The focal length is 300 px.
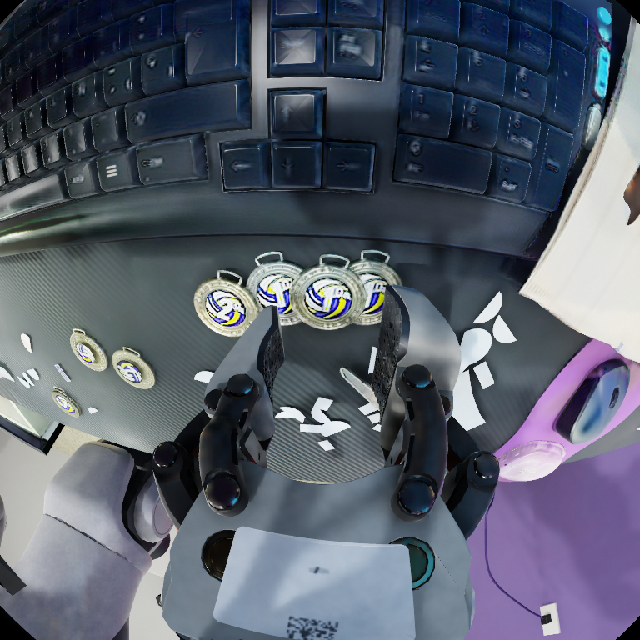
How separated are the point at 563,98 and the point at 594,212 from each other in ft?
0.157

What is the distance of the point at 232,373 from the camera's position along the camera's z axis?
3.82 inches

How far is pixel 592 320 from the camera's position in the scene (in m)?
0.114

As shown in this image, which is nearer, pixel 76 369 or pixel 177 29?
pixel 177 29

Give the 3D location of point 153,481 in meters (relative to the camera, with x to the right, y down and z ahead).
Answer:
(-0.317, 0.308, 0.455)

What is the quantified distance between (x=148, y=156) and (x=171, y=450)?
0.344ft

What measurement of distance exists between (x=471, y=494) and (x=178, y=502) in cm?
7.7

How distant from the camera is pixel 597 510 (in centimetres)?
44.7

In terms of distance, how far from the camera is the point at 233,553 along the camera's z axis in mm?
50

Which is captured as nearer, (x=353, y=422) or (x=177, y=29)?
(x=177, y=29)

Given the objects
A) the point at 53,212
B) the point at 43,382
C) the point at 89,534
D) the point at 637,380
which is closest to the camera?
the point at 53,212

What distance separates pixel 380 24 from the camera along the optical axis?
61 mm

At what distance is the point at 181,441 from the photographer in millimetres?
83

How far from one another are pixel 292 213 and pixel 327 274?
0.107ft

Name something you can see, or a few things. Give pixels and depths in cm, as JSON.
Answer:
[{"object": "silver medal", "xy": [312, 291], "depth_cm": 13.8}, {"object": "computer mouse", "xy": [612, 389], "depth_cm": 14.5}]

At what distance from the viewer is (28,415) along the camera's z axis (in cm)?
36.1

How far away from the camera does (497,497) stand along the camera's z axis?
96.3cm

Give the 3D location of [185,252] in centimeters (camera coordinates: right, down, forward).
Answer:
(-6.6, -3.3, 13.4)
